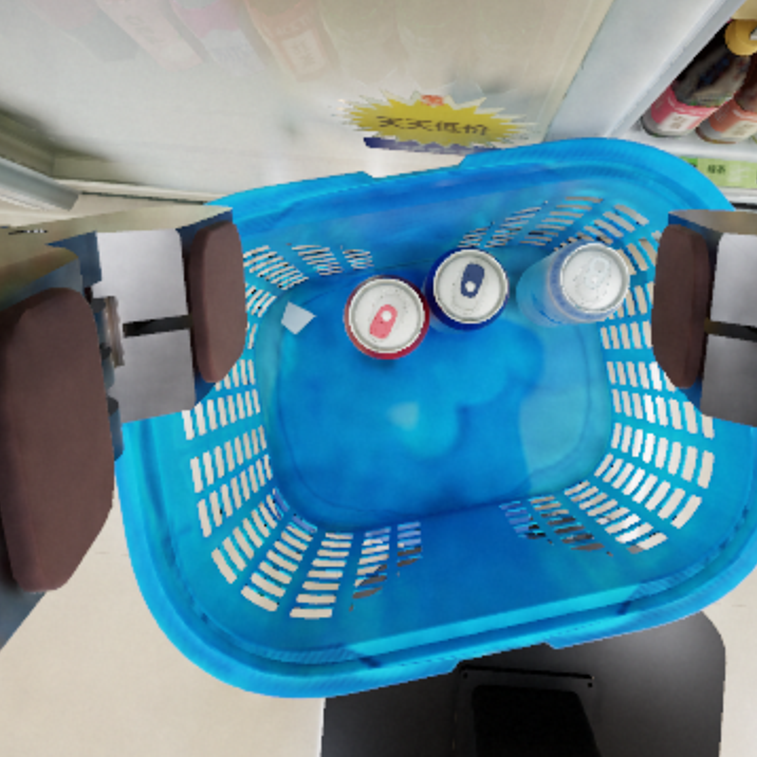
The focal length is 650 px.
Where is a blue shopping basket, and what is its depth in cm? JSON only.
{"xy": [453, 447], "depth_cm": 64.5}
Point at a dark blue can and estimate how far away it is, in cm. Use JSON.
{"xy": [483, 292], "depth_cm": 48.8}
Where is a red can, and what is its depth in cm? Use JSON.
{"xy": [400, 324], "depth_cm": 48.3}
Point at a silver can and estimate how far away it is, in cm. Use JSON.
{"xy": [597, 271], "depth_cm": 49.9}
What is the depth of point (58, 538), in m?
0.066
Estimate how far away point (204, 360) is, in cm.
11.9
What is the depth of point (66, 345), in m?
0.070
